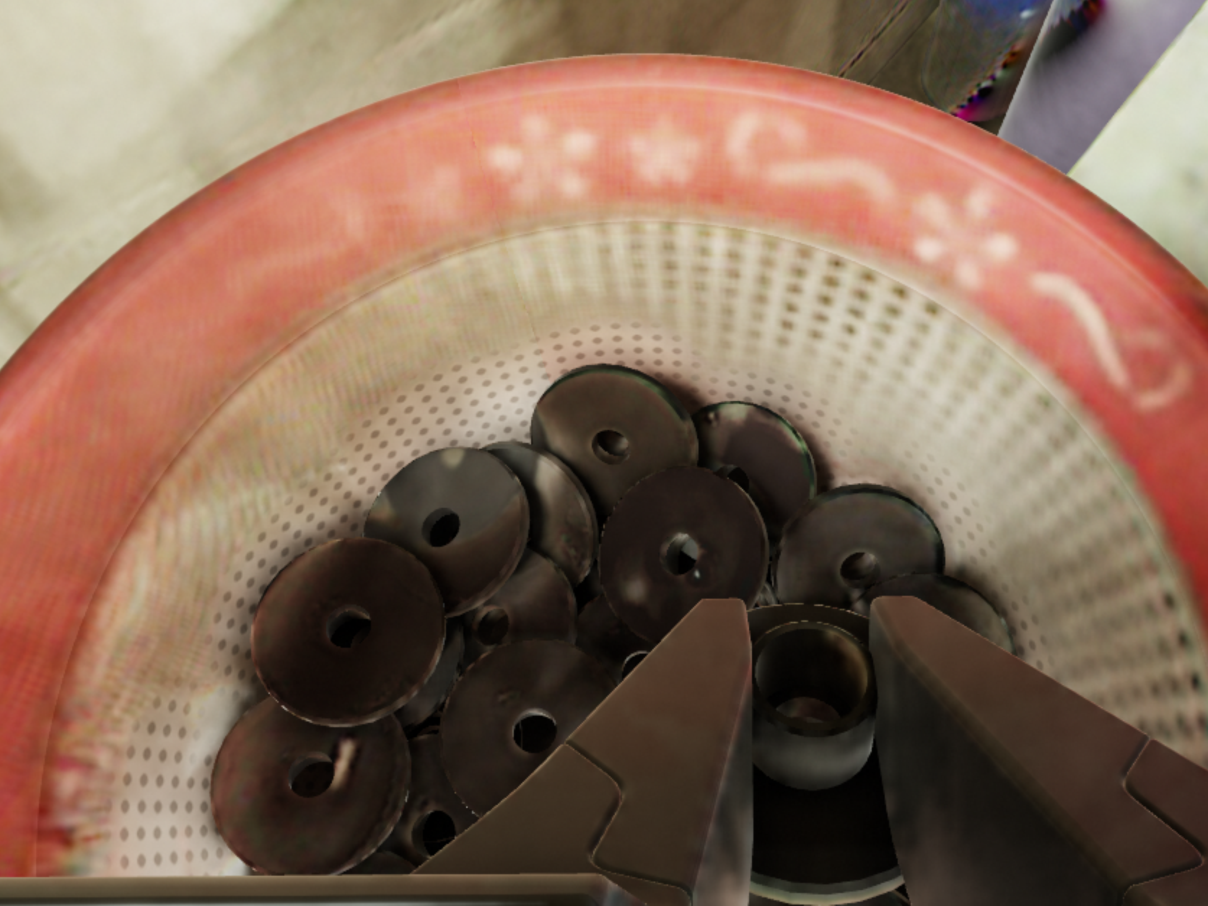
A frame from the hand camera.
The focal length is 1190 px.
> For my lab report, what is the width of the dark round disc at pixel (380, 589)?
1.2 inches
